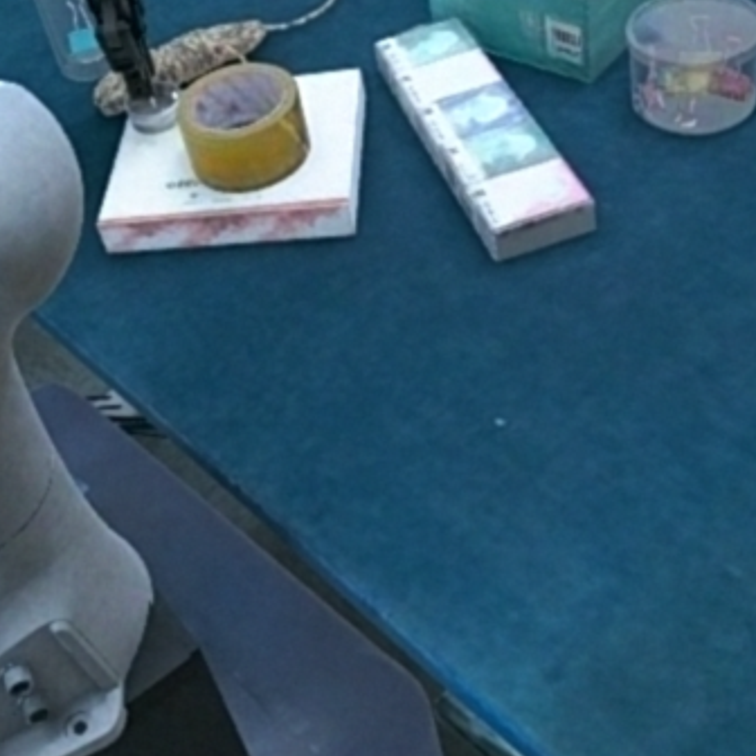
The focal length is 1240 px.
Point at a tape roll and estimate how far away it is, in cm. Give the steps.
Position in the image: (248, 151)
Edges: (184, 143), (303, 113)
Size in pixels = √((303 − 184)² + (143 − 113)²) = 123 px
Physical size ≈ 9.7 cm
Depth = focal length × physical size ÷ size in pixels = 1240 × 9.7 ÷ 123 = 97.8 cm
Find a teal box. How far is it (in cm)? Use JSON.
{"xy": [554, 3], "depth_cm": 101.7}
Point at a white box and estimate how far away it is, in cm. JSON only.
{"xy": [145, 176], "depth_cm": 103.0}
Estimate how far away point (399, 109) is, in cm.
107.5
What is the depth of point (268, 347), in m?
0.897
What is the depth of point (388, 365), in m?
0.860
